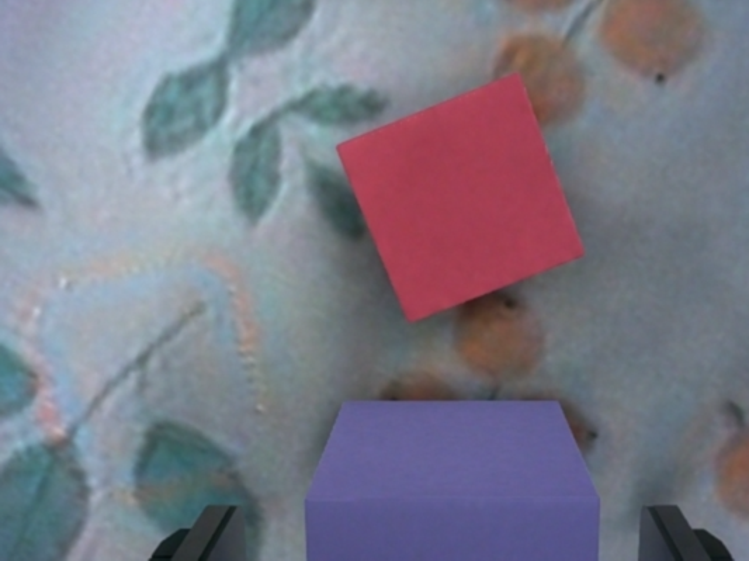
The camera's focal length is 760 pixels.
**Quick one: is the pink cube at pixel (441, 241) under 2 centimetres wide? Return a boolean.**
False

